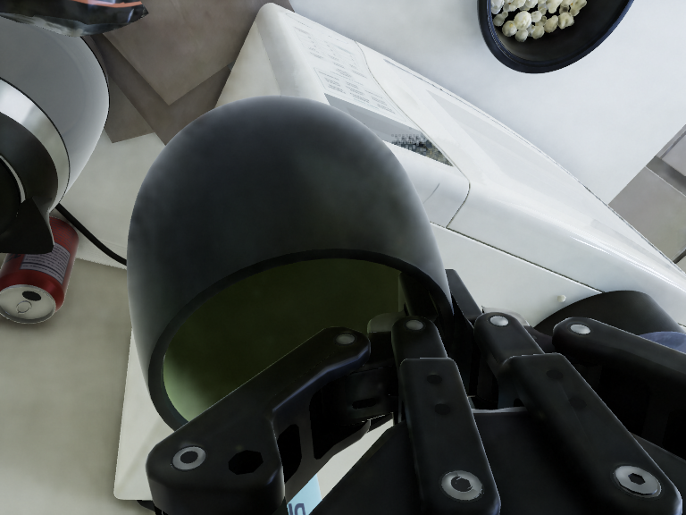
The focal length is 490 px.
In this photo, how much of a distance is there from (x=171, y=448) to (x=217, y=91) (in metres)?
0.507

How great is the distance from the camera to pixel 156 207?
0.136 metres

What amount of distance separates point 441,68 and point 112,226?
444 millimetres

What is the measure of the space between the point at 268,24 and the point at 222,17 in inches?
3.28

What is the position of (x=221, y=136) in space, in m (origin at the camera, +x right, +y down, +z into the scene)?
(-0.035, -0.035, 0.142)

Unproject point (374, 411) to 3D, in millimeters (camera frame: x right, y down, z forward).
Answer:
(8, 39, 124)

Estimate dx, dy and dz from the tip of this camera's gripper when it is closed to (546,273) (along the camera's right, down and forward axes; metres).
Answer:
(0.125, -0.001, 0.200)

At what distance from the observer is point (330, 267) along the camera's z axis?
0.231 meters

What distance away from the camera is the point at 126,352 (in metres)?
0.576

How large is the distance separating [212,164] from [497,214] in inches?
9.16

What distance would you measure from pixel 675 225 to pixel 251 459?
4.056 feet

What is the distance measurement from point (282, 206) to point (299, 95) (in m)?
0.219

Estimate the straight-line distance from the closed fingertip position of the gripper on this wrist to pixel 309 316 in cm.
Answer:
6.7

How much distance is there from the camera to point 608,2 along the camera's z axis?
21.04 inches

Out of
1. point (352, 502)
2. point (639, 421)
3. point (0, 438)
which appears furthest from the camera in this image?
point (0, 438)

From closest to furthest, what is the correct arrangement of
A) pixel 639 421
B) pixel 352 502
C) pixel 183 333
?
pixel 352 502, pixel 639 421, pixel 183 333

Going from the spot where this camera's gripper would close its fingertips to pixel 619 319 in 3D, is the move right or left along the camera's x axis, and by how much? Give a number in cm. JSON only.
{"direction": "right", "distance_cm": 18.7}

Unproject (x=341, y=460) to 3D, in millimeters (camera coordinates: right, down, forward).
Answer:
(-1, 200, 486)

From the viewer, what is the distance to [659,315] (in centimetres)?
39.5

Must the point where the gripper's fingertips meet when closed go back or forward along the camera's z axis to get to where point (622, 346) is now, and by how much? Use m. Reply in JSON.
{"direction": "back", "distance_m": 0.059}

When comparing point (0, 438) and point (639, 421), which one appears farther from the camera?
point (0, 438)

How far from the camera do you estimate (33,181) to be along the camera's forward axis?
0.340 m

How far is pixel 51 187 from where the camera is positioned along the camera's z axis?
0.360m

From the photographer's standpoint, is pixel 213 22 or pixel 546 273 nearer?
pixel 546 273

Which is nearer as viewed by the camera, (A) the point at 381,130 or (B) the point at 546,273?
(A) the point at 381,130

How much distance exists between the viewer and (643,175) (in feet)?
3.820

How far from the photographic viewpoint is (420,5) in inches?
20.87
